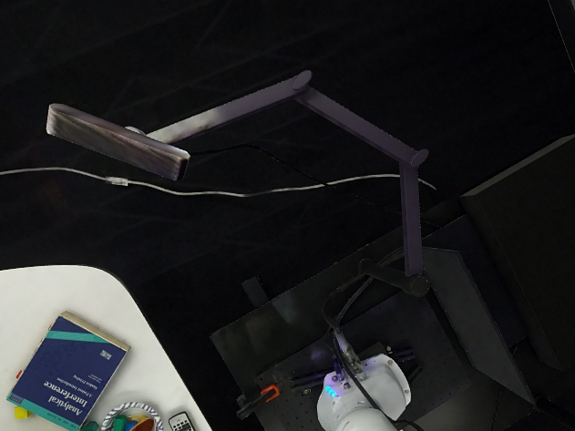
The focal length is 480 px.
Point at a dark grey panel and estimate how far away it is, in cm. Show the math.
Pixel: (450, 261)
Endpoints: (438, 229), (524, 398)
Apparent span = sqrt((524 - 438)**2 + (398 - 229)**2) = 190 px
Physical span ~ 42.1 cm
Depth = focal length * physical span / apparent span = 480 * 42.1 / 190 = 106.4 cm
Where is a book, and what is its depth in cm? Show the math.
Pixel: (67, 346)
Endpoints: (39, 416), (95, 327)
Apparent span = sqrt((95 - 39)**2 + (416 - 327)**2) = 105 px
Physical span ~ 25.0 cm
Depth = focal length * physical span / apparent span = 480 * 25.0 / 105 = 114.3 cm
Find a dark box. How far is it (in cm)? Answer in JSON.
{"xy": [564, 249], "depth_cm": 113.9}
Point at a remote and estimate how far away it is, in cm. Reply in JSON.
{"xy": [188, 430], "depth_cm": 125.4}
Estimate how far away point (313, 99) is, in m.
0.752
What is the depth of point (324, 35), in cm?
200.7
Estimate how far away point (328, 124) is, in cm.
203.0
